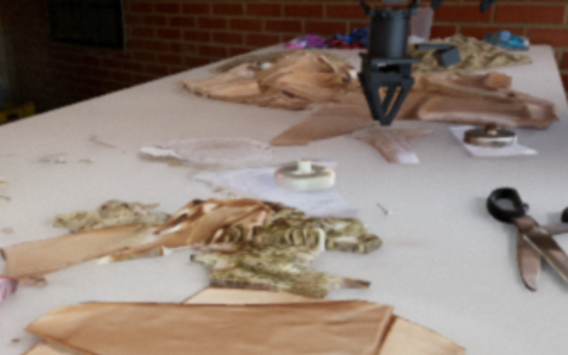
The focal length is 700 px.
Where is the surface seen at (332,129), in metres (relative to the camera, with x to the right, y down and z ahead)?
(0.072, -0.072, 1.130)

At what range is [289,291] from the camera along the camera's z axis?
531 millimetres

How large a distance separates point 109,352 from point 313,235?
0.250 metres

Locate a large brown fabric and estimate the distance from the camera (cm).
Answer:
(485,99), 138.2 cm

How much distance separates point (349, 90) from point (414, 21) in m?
1.134

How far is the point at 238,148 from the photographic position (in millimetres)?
1000

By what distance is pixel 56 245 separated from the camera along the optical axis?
61.4cm

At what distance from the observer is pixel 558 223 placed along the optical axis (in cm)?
69.3

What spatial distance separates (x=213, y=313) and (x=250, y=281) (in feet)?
0.221

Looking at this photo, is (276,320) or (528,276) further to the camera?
(528,276)

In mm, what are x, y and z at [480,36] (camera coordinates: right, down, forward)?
(676, -485, 2643)

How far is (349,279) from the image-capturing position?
1.805 ft

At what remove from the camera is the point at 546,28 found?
2.484 meters

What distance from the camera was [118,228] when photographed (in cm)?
65.8

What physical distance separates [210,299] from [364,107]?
2.818ft

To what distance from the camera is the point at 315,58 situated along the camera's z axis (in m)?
1.568
